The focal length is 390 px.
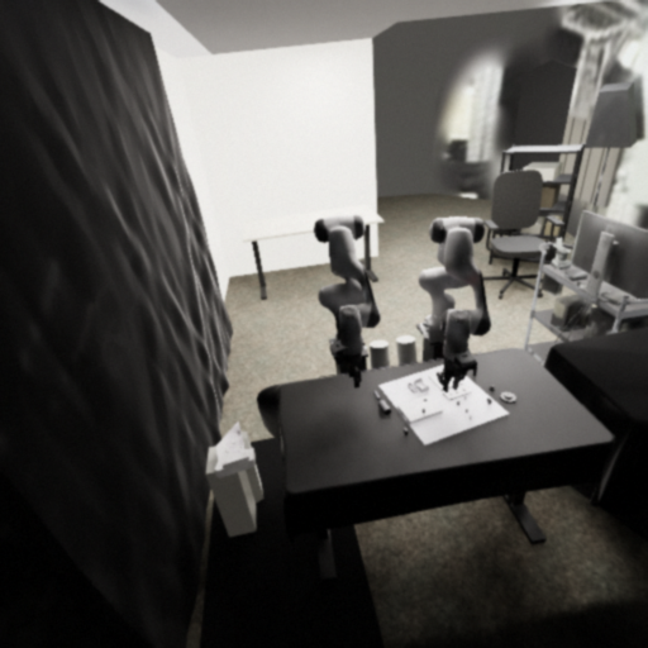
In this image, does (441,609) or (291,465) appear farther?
(441,609)

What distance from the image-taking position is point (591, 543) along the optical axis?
179.6cm

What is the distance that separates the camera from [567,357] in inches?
73.60

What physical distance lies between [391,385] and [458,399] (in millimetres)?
291

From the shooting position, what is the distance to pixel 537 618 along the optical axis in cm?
156.9

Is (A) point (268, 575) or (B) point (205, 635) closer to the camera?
(B) point (205, 635)

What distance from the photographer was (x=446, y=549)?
1.835 meters

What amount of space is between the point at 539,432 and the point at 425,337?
736 mm

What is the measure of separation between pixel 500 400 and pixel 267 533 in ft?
4.357

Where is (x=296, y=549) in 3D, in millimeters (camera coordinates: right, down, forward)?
(-134, 1109, 1899)

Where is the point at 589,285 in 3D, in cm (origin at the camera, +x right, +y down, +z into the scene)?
(151.8, -22.1, 221.5)

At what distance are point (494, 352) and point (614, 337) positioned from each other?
2.146ft

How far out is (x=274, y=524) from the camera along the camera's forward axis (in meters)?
2.025

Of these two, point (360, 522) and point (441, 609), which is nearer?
point (360, 522)

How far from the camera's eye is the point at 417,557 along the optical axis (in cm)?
181.8

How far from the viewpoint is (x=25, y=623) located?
1000mm

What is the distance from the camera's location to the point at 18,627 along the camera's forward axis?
3.200 ft
